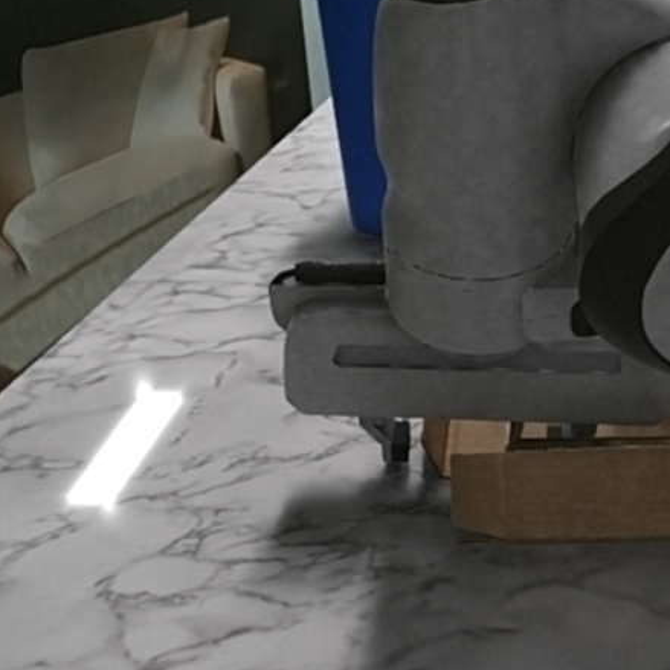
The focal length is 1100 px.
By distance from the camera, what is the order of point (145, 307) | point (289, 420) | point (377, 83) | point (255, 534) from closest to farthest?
point (377, 83) → point (255, 534) → point (289, 420) → point (145, 307)

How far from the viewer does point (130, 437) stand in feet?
2.246

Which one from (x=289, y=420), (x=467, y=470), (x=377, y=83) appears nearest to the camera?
(x=377, y=83)

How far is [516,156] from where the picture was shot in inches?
16.89

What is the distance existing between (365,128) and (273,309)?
1.261 feet

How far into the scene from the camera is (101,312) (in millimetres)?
859

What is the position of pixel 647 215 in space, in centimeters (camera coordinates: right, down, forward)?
(10.3, -3.9, 35.6)

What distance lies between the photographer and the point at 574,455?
51.7 cm

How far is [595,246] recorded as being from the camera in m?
0.374

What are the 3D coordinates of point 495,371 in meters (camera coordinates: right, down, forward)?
(0.080, 0.018, 0.544)

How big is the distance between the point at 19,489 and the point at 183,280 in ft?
0.972

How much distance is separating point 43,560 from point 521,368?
26.3 cm

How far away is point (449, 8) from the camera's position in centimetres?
39.6

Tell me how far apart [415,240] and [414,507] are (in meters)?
0.176

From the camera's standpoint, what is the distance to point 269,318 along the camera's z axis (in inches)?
32.38

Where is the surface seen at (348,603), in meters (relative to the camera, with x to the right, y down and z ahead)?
(0.007, 0.127, 0.525)

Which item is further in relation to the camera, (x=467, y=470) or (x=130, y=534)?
(x=130, y=534)

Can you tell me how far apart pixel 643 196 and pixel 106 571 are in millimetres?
343

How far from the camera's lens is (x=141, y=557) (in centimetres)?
57.4

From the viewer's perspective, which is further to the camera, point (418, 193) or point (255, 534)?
point (255, 534)

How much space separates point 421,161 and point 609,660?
0.229 metres

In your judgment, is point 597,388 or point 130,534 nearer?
point 597,388

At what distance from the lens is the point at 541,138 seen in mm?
428
